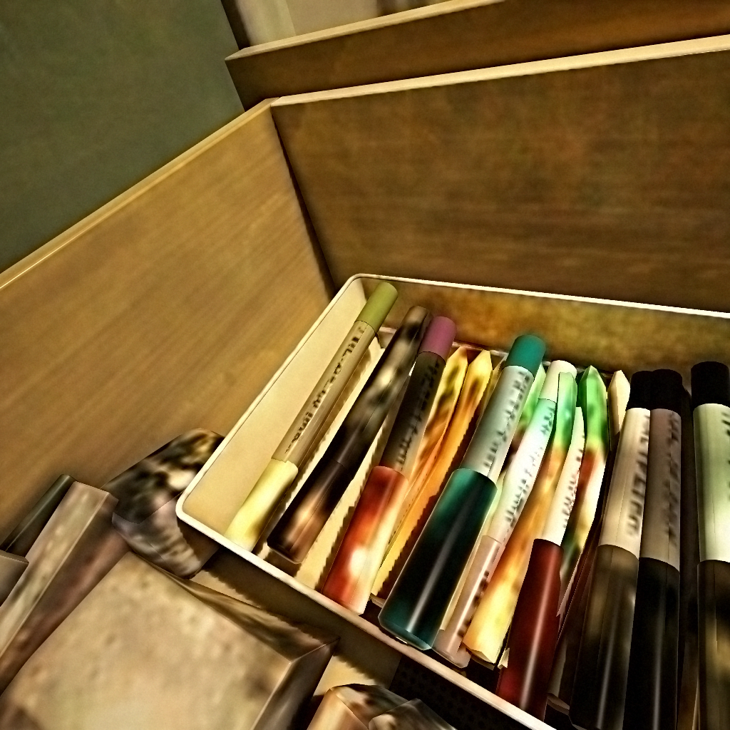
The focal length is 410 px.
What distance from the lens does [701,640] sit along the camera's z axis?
0.108 metres

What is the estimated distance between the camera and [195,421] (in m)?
0.228

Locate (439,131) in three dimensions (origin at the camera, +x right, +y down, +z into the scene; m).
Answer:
(0.034, -0.108, 0.191)

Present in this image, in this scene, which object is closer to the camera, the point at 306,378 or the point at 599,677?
the point at 599,677

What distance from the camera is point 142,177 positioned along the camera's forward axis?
9.08 inches

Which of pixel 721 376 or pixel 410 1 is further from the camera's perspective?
pixel 410 1

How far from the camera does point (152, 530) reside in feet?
0.538

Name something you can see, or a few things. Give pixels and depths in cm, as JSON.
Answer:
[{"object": "red marker", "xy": [519, 675], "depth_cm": 12.0}, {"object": "rectangular block", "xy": [60, 562], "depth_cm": 15.0}, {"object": "teal marker", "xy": [409, 621], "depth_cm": 11.2}]

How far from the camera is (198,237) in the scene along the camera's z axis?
0.206 meters

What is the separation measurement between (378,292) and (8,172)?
17.3 cm

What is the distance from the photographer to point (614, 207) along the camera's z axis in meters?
0.179

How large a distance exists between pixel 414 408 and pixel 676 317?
11.2cm

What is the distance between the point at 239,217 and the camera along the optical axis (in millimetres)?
224

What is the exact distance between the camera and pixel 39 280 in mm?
153

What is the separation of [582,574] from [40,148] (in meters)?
0.285

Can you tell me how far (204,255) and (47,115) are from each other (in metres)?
0.089

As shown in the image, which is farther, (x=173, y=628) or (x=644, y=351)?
(x=644, y=351)

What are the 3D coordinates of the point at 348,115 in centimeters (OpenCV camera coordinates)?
(-0.8, -12.5, 20.7)
